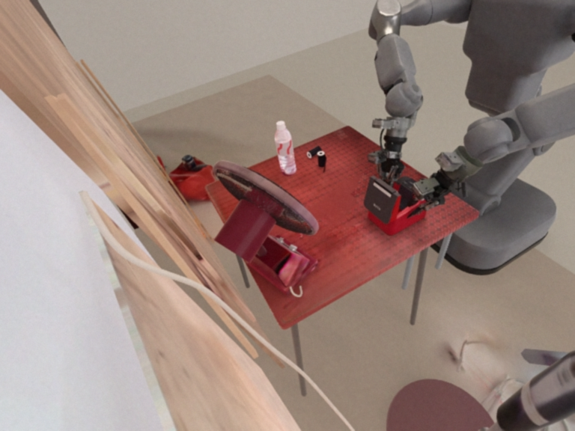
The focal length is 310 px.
| larger camera distance the red table fan @ x=252, y=233 or the plastic water bottle @ x=280, y=141 | the plastic water bottle |
| depth to pixel x=376, y=126 | 908 mm |
| pixel x=388, y=106 depth value | 920 mm |
